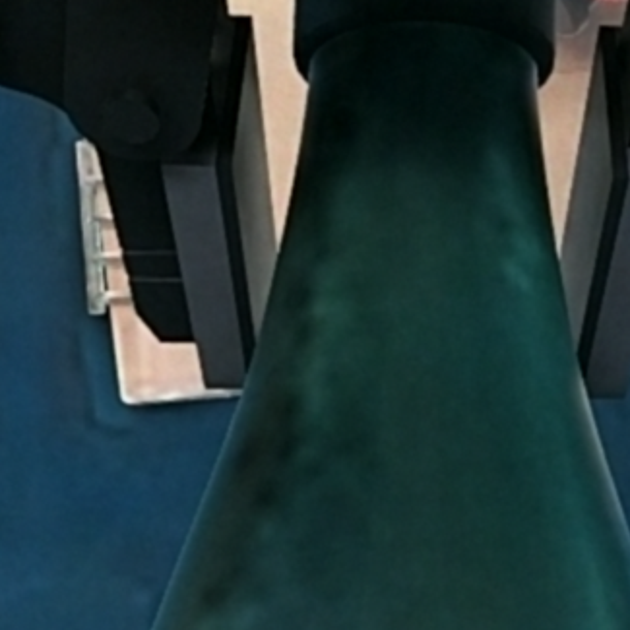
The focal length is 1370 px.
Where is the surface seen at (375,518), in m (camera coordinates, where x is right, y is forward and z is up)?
(0.005, 0.117, -0.017)

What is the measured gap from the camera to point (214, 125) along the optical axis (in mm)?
132

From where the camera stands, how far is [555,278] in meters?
0.137

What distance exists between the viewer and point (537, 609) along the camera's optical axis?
0.374 feet

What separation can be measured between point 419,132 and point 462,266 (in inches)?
0.57

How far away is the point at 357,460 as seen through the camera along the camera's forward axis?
12.0 centimetres

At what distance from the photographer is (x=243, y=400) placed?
13.6 centimetres

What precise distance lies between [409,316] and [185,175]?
0.082 ft

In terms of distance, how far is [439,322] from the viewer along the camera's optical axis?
0.415ft

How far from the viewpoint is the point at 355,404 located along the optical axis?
12.4cm

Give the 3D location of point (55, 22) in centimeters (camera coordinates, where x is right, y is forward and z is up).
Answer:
(-2.2, 12.5, 2.5)

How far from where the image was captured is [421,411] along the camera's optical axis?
12.2 centimetres

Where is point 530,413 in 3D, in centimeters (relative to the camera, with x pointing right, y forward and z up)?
(2.0, 12.5, -0.9)

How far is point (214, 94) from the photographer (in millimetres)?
130
